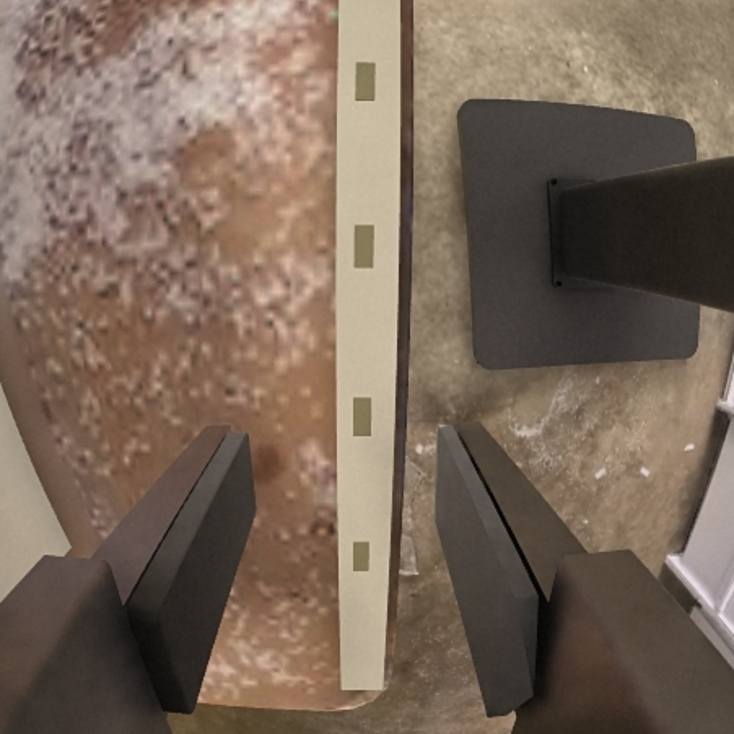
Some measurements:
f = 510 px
The range from the camera to the off-white trim strip @ (367, 49) is 9.3 cm.
Point (461, 116) and the off-white trim strip @ (367, 49) sit about 79.7 cm from each other.
Measured from the camera, point (685, 663) is 2.2 cm away.
Point (640, 313) appears at a camera distance of 86.7 cm.
Measured from the camera, point (541, 176) is 81.0 cm away.
